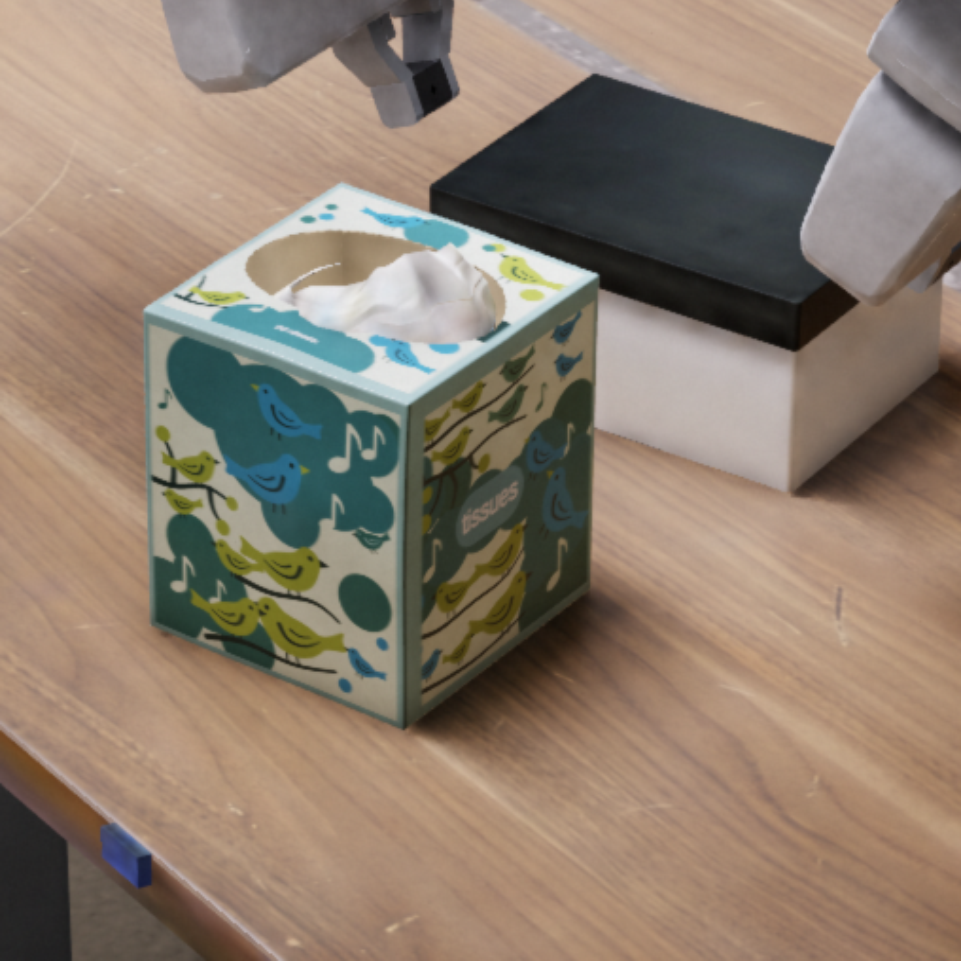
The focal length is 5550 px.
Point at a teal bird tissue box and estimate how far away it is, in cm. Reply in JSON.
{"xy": [337, 509], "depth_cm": 185.5}
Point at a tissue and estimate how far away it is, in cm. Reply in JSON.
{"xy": [386, 292], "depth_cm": 185.4}
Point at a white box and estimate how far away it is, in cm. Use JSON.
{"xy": [695, 401], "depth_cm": 203.0}
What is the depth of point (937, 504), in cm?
202.1
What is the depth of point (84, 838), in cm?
185.0
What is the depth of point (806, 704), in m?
1.902
